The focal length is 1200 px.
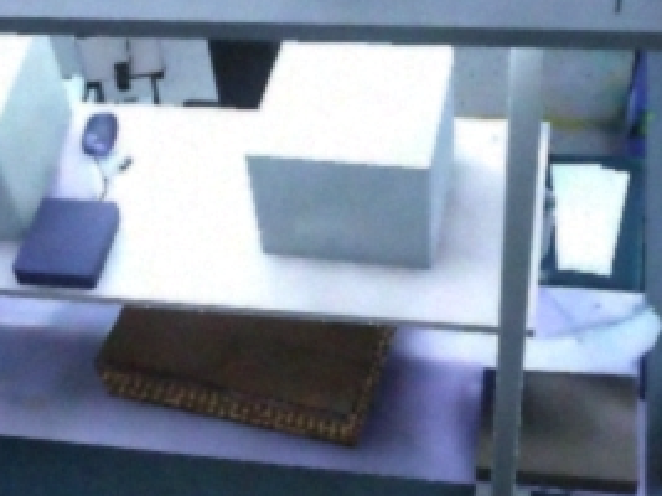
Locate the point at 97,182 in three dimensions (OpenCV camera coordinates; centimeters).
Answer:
(-37.0, -10.4, 189.8)

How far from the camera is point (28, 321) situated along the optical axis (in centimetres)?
225.8

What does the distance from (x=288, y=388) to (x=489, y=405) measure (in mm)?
334

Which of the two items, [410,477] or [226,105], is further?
[226,105]

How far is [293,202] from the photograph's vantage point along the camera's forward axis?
5.465 ft

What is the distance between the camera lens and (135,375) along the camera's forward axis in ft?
6.68

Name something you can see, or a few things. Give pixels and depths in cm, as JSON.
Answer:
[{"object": "white sheet", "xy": [586, 207], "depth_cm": 234.0}]

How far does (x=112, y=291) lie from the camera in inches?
68.47

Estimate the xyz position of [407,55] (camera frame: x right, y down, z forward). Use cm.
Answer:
(10.7, -27.0, 172.5)

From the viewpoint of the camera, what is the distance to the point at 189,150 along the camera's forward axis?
193.1cm

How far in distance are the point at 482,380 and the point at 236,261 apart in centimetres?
55.6

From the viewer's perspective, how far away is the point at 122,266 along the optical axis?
177.1cm

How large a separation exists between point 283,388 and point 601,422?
51.6cm

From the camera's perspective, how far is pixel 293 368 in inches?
78.59

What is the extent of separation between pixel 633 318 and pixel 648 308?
3.4 cm

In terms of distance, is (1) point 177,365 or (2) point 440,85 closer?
(2) point 440,85

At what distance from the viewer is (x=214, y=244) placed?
1.79 m
